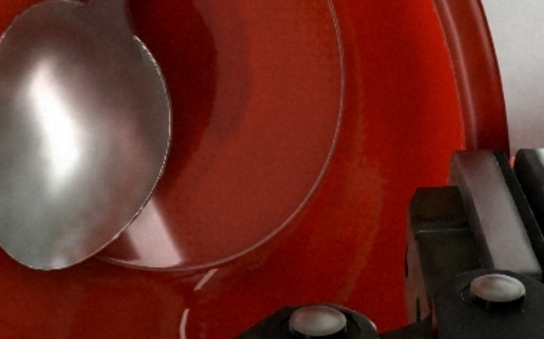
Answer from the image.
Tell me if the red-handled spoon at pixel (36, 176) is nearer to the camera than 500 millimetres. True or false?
True
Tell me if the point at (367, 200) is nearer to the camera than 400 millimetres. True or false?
True
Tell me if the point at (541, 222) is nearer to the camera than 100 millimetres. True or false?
False
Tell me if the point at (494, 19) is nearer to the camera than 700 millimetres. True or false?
True
